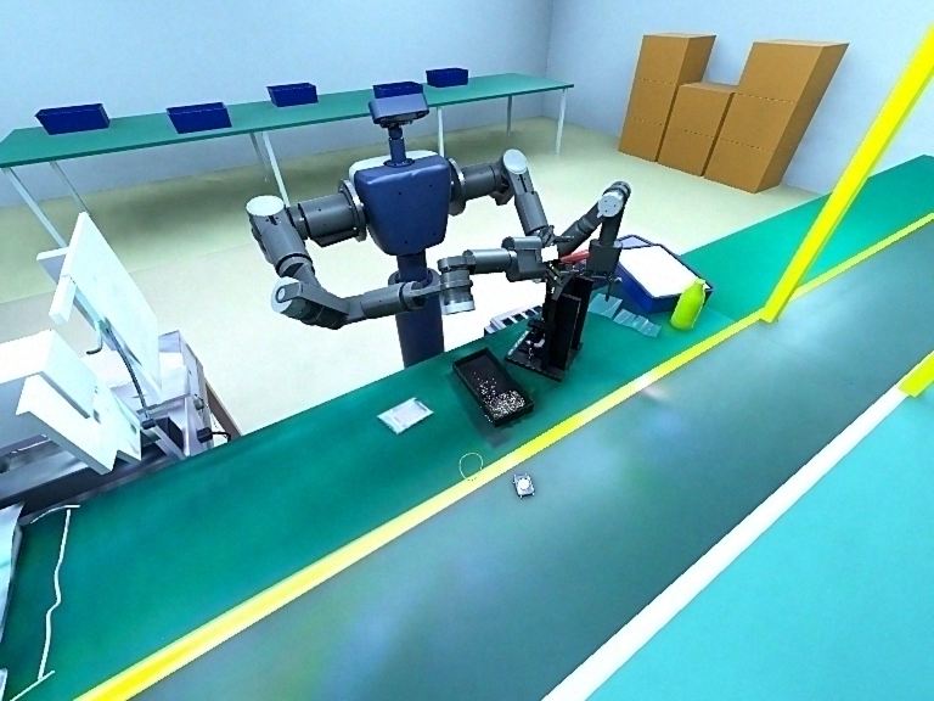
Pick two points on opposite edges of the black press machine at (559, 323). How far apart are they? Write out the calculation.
Physical size ≈ 28.9 cm
Opposite edges: (532, 371), (587, 277)
Size in the image = √((587 - 532)² + (371 - 277)²) = 109 px
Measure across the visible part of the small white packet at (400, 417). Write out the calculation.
Physical size ≈ 10.7 cm
Opposite edges: (387, 424), (425, 405)
Size in the image = √((425 - 387)² + (424 - 405)²) = 42 px
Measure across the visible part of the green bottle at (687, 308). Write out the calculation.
Physical size ≈ 16.2 cm
Opposite edges: (679, 328), (700, 278)
Size in the image = √((700 - 679)² + (328 - 278)²) = 54 px
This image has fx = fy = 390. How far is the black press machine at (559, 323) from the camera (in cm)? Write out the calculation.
Distance = focal length × physical size / size in the image = 390 × 28.9 / 109 = 103.4 cm
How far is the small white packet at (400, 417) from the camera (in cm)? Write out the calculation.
Distance = focal length × physical size / size in the image = 390 × 10.7 / 42 = 99.4 cm
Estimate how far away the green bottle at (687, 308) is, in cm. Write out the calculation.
Distance = focal length × physical size / size in the image = 390 × 16.2 / 54 = 117.0 cm
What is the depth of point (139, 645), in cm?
65.3
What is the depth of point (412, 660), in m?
0.633
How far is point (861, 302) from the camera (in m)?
1.334
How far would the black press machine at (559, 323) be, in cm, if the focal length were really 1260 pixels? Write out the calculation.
Distance = focal length × physical size / size in the image = 1260 × 28.9 / 109 = 334.1 cm
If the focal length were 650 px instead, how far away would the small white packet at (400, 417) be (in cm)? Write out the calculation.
Distance = focal length × physical size / size in the image = 650 × 10.7 / 42 = 165.6 cm
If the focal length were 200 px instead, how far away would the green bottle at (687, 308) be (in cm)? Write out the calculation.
Distance = focal length × physical size / size in the image = 200 × 16.2 / 54 = 60.0 cm
